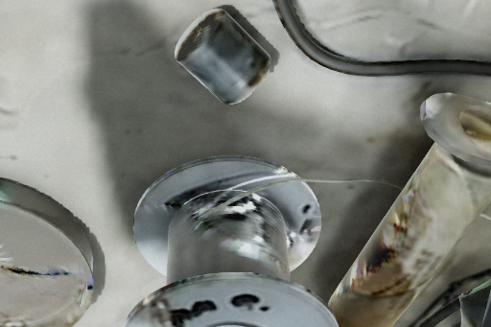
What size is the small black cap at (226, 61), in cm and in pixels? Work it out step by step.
Physical size: about 2.0 cm
Edges: (190, 25), (255, 90)
Apparent size = sqrt((255 - 190)^2 + (90 - 25)^2) = 92 px
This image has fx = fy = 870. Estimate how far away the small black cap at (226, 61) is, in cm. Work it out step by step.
Distance = focal length * physical size / apparent size = 870 * 2.0 / 92 = 18.9 cm
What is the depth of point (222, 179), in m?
0.22
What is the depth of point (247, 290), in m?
0.19
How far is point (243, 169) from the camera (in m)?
0.22
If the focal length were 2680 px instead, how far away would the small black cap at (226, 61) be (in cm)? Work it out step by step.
Distance = focal length * physical size / apparent size = 2680 * 2.0 / 92 = 58.3 cm
